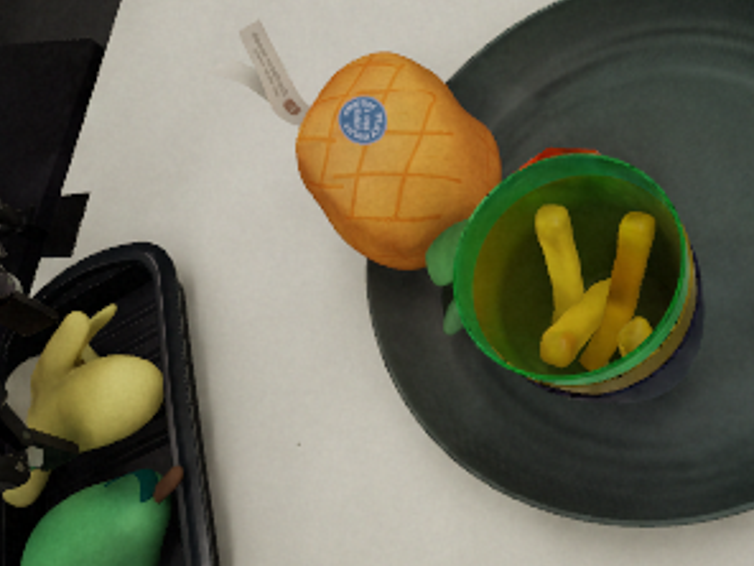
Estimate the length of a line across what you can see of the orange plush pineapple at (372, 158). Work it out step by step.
True size: about 7.7 cm
Opposite edges: (321, 208), (447, 88)
Size in pixels = sqrt((447 - 321)^2 + (208 - 88)^2) = 174 px
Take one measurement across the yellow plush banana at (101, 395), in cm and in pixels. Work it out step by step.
True size: about 6.9 cm
Opposite edges: (48, 343), (136, 430)
Size in pixels = sqrt((136 - 48)^2 + (430 - 343)^2) = 124 px
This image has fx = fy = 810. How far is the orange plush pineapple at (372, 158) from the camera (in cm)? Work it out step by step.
Distance from the camera = focal length * true size / size in pixels = 810 * 7.7 / 174 = 35.8 cm
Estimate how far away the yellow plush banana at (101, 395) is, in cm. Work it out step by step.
Distance from the camera = focal length * true size / size in pixels = 810 * 6.9 / 124 = 45.1 cm
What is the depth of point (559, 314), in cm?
31.1
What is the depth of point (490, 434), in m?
0.367
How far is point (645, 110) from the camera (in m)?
0.395
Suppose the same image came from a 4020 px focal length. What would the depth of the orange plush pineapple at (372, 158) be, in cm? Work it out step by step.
Distance from the camera = focal length * true size / size in pixels = 4020 * 7.7 / 174 = 177.9 cm
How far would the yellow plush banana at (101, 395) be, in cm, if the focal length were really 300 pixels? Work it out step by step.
Distance from the camera = focal length * true size / size in pixels = 300 * 6.9 / 124 = 16.7 cm
